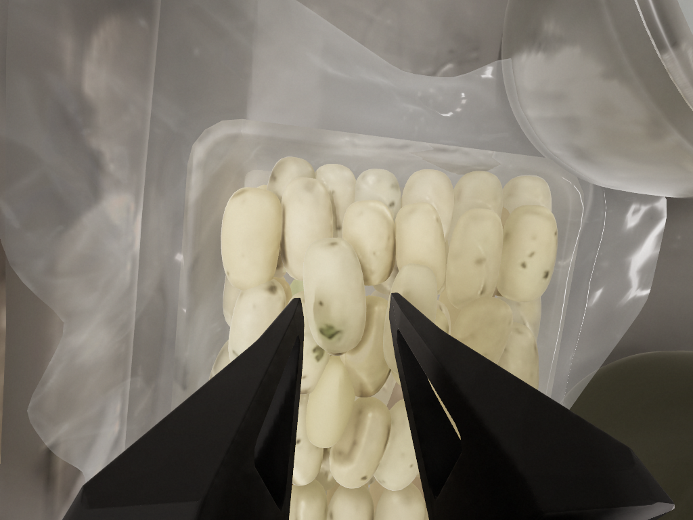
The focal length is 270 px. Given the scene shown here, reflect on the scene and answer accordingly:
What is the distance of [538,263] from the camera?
0.151m

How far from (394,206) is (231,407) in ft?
0.462

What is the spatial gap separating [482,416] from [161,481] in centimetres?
5.1

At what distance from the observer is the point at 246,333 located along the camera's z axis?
0.492ft

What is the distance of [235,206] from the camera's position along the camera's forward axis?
5.58 inches

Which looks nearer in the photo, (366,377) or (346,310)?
(346,310)

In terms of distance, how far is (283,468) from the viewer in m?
0.079

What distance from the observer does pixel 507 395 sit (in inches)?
1.99

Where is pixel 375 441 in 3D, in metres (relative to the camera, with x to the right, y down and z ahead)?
(0.017, 0.105, 0.154)

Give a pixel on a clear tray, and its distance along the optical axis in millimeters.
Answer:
(450, 156), 170 millimeters

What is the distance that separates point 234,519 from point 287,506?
0.046 meters

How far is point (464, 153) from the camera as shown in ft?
0.557

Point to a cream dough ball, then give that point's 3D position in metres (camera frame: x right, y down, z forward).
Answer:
[324, 265], at (-0.010, 0.002, 0.122)

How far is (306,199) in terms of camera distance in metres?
0.147

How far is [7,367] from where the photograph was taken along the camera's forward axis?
11.7 centimetres

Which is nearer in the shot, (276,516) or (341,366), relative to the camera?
(276,516)

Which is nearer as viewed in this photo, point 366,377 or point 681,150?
point 681,150

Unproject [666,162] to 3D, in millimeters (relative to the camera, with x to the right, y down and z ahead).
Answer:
(130, -39, 107)

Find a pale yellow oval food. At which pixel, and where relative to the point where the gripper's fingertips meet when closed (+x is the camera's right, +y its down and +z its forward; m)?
[534, 271], offset (0.107, -0.013, 0.040)

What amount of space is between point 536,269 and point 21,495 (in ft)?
0.946
